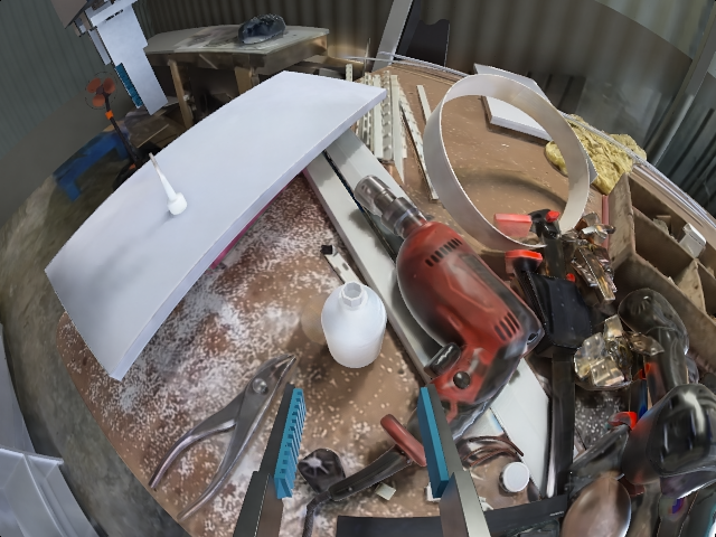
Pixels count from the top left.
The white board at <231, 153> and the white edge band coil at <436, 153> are 23.1 centimeters apart.
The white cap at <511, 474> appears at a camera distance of 20.4 centimeters.
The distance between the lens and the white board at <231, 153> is 31.7 centimeters.
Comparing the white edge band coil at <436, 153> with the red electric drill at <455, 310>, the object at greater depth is the white edge band coil.
